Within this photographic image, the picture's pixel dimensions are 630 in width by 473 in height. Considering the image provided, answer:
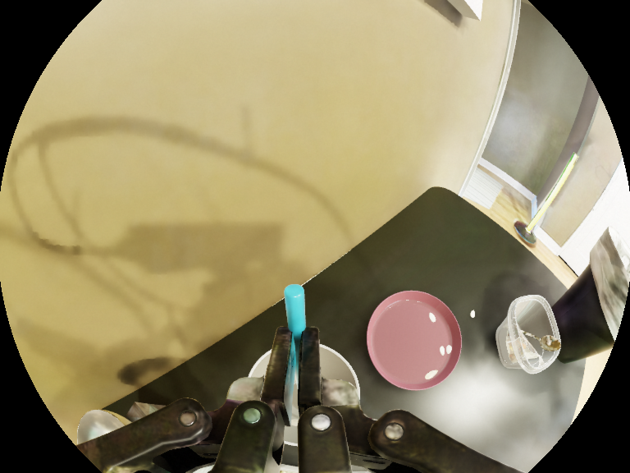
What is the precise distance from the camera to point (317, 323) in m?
0.364

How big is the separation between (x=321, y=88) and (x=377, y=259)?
1.179 feet

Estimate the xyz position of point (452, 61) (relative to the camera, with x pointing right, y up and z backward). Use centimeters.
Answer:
(29.3, 37.1, -29.5)

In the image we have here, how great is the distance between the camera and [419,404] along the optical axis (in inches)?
10.13

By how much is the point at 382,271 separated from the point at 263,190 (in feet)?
1.027

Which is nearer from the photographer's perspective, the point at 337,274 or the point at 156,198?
the point at 156,198

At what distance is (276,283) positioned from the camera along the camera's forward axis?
0.358 meters

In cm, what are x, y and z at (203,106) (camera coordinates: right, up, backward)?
(-8.4, 9.7, -12.9)

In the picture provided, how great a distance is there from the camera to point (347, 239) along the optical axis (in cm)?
43.9

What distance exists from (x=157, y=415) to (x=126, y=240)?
0.549 ft

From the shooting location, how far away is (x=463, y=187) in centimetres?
124.7

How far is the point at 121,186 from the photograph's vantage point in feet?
0.386

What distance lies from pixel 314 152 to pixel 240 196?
0.097 meters

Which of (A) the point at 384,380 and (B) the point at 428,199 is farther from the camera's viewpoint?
(B) the point at 428,199

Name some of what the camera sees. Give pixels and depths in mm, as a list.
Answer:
- pink plate (403, 354): 317 mm

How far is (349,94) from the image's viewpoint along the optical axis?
0.212m

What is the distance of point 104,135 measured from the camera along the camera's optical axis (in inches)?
3.45

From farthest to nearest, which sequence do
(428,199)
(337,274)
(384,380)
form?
(428,199) > (337,274) > (384,380)
